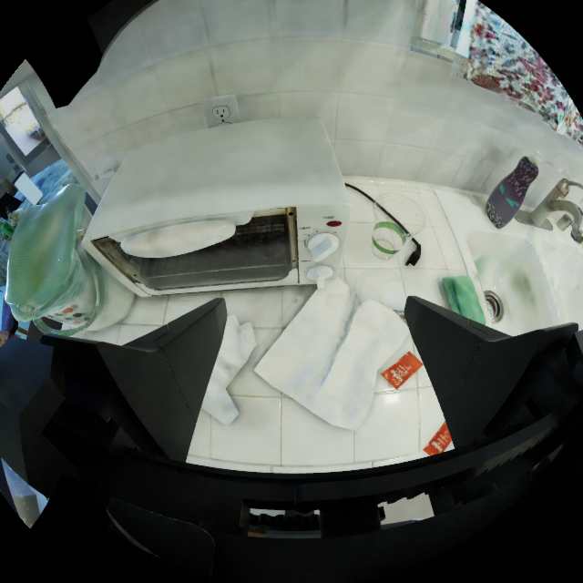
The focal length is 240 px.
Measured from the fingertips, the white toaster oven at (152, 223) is 234 mm away.
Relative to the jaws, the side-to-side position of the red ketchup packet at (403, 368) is 165 mm to the right.
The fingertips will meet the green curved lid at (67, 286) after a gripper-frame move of 336 mm to the left, 45 mm down and 123 mm forward.
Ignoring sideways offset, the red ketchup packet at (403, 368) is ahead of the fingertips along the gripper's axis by 165 mm.
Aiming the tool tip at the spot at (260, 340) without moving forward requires 65 mm to the left and 185 mm down.
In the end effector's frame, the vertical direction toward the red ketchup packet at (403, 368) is down.
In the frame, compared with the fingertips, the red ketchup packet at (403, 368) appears lower.
